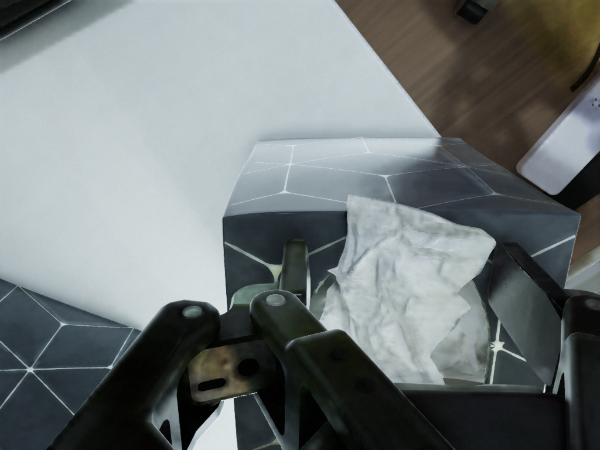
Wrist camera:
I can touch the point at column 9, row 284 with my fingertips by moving 212 millimetres left, 77 millimetres down and 124 millimetres forward.
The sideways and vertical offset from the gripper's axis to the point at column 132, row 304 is 139 millimetres left and 92 millimetres down.
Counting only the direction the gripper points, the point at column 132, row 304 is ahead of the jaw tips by 127 millimetres.
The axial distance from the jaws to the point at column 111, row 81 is 128 millimetres.
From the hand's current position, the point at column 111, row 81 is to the left.
